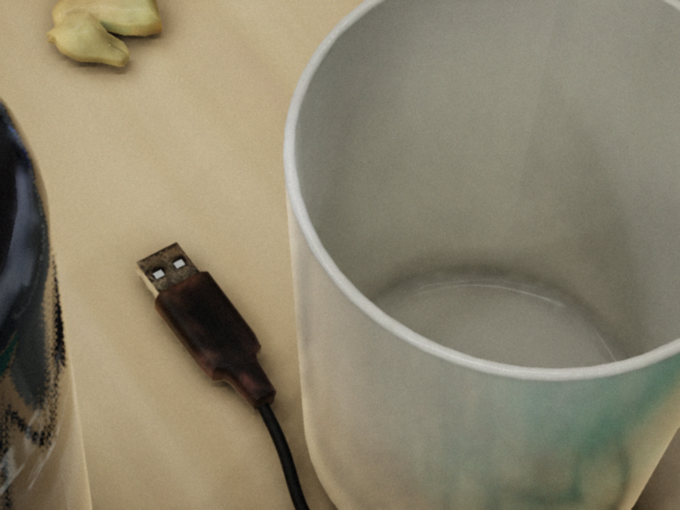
- pixel 282,155 behind pixel 522,104 (depth) (cm): 7.7
- farther from viewpoint pixel 227,204 vs pixel 65,452: pixel 227,204
- the black cable located at 192,323 range from camera (cm): 52.5
- distance from camera to pixel 516,166 (cm): 50.4
- pixel 265,248 depth (from camera) (cm): 54.8
- direct distance the black cable located at 192,323–pixel 53,120 (cm): 7.6
- pixel 53,120 depth value (cm): 56.5
